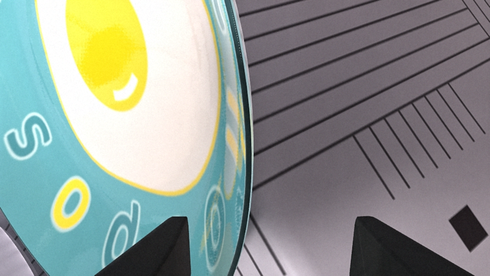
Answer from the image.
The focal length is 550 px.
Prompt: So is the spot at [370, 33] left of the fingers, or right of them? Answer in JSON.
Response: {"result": "right"}

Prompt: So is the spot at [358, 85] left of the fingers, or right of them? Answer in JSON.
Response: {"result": "right"}

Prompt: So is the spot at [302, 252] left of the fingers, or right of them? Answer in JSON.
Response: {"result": "right"}

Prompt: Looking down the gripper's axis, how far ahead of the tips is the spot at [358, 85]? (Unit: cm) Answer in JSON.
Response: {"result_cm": 13.9}

